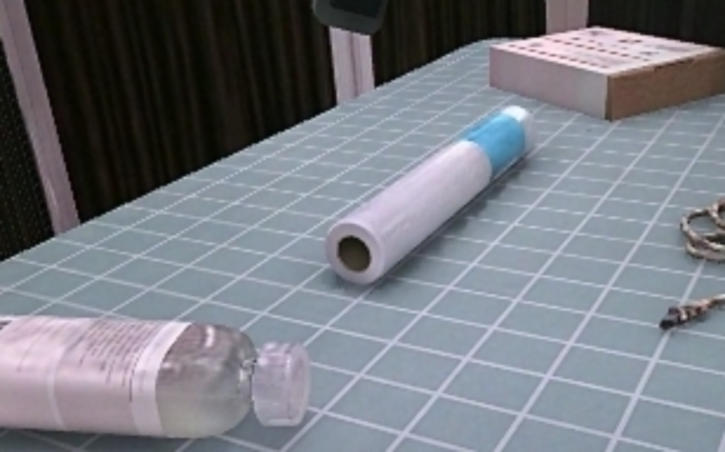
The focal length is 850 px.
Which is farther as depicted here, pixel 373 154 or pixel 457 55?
pixel 457 55

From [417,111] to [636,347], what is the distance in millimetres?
539

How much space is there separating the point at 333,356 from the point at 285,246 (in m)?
0.170

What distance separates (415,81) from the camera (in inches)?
43.28

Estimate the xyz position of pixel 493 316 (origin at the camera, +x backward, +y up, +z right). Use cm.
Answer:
(-51.6, -5.6, 8.0)

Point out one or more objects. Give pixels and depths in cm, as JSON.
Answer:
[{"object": "plastic bottle", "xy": [137, 389], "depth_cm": 40.3}]

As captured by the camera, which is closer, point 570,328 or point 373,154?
point 570,328

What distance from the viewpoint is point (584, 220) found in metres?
0.645

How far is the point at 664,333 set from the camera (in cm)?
48.2

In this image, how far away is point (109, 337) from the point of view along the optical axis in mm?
430

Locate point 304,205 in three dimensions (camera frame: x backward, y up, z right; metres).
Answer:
(-0.716, 0.015, -0.047)

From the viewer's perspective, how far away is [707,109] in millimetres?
897

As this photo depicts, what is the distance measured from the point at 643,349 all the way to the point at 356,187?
0.342 meters

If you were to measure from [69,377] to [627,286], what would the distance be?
33.8cm

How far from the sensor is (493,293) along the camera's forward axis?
1.787 ft

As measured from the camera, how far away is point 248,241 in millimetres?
654

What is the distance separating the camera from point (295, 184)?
0.767 m
